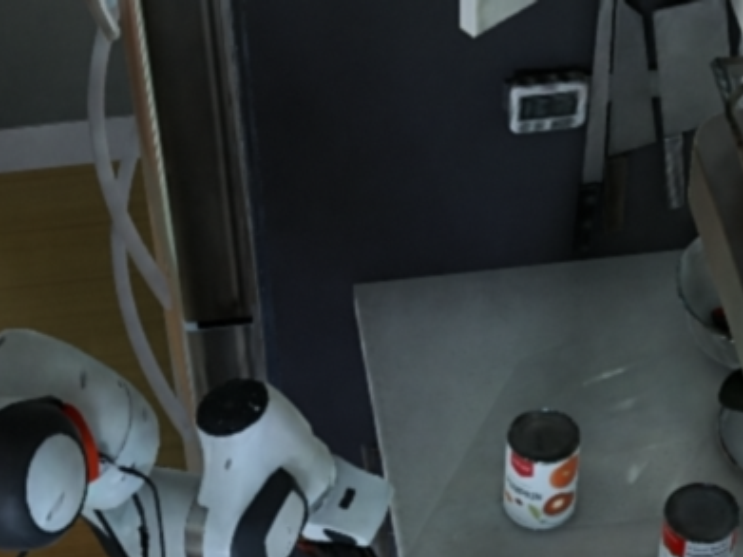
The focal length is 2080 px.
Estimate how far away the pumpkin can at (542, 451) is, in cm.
223.5
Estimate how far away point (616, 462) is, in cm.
222.4
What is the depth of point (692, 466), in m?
2.22
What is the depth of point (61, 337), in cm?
358.8
